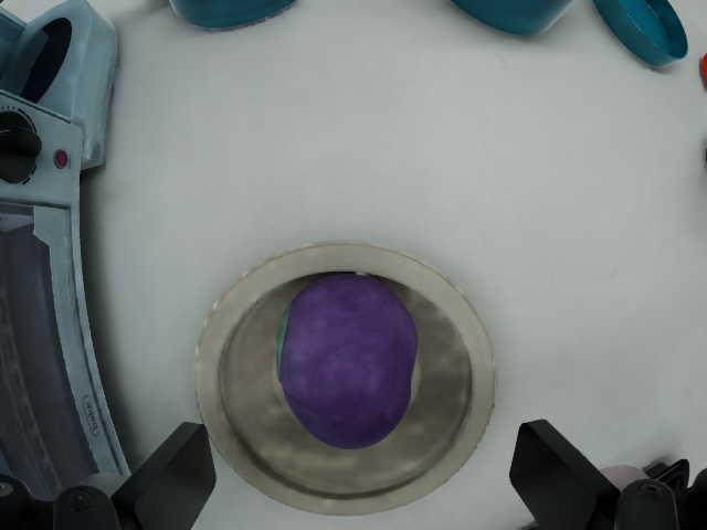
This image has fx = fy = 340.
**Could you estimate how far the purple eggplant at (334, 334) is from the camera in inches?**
5.0 inches

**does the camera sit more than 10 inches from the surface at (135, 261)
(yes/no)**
No

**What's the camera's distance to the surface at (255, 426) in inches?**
7.1 inches

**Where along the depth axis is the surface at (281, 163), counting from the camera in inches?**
7.4 inches

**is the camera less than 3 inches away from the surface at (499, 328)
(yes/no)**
No

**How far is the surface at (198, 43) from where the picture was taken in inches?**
7.3 inches

